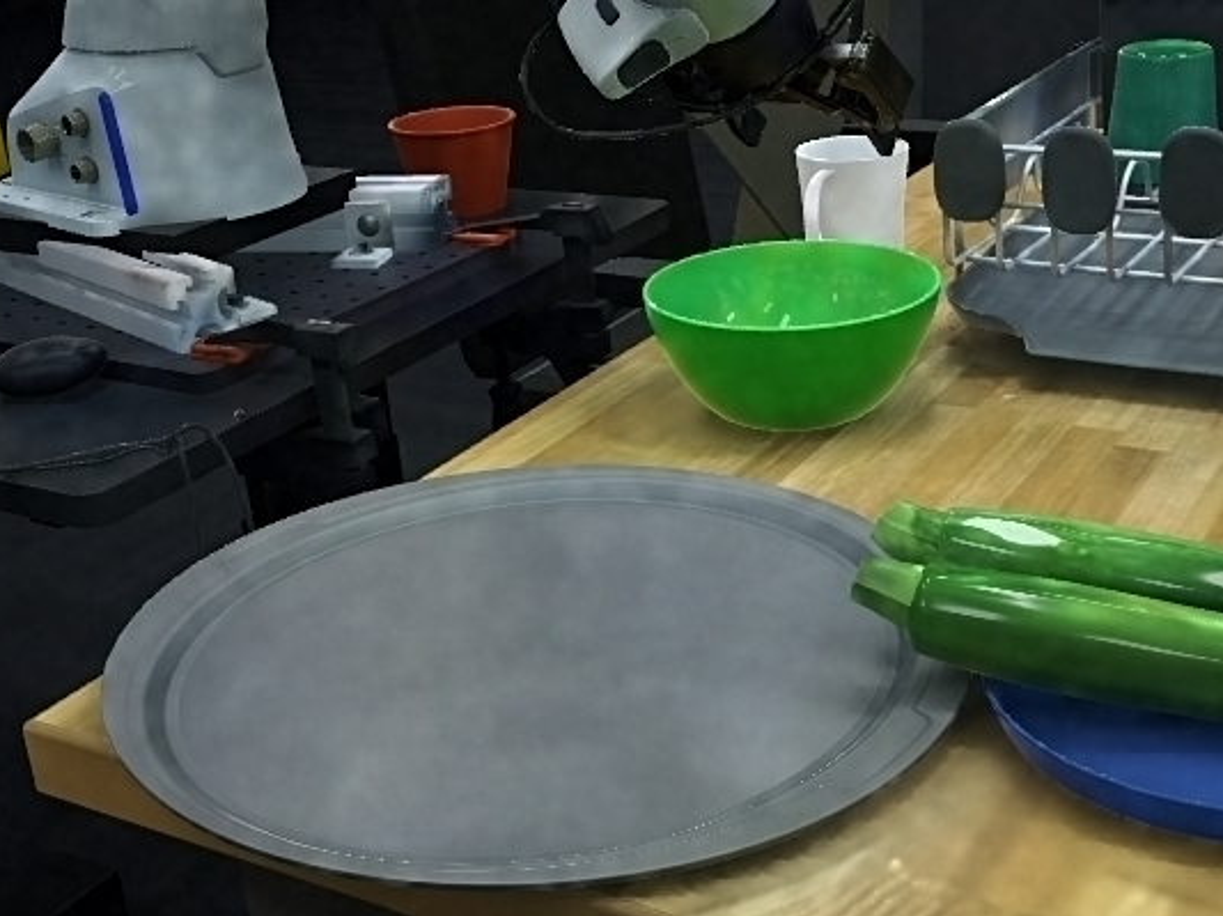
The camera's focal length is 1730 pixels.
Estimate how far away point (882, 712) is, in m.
0.634
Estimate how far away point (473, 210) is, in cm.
129.6
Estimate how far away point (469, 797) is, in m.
0.607
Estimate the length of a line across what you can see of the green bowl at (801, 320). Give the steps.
Real size ≈ 13.8 cm
Edge pixels: (656, 336), (927, 336)
Size in pixels = 927 - 656 = 271 px
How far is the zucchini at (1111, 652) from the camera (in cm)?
60.2
